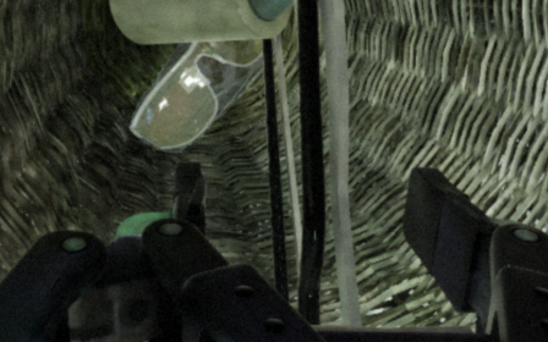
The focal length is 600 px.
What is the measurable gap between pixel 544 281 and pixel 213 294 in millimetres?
55

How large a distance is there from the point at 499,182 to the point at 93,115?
23.3cm

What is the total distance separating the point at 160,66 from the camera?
0.413 m

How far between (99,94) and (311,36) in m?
0.251

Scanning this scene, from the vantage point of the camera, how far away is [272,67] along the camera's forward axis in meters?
0.342

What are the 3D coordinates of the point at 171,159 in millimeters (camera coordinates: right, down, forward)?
(-70, -9, 400)

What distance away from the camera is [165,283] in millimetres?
108

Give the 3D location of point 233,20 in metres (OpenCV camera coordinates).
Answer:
(-0.023, -0.085, 0.325)

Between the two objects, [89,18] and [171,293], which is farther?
[89,18]

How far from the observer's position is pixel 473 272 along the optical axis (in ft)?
0.463

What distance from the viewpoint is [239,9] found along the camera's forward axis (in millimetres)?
317

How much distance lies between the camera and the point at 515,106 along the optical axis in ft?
0.969

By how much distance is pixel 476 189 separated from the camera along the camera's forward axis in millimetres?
310

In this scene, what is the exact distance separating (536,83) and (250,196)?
0.173 metres

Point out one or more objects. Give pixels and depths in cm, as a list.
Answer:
- black hanger (307, 303): 17.7 cm

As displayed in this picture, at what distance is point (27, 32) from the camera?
0.860 ft
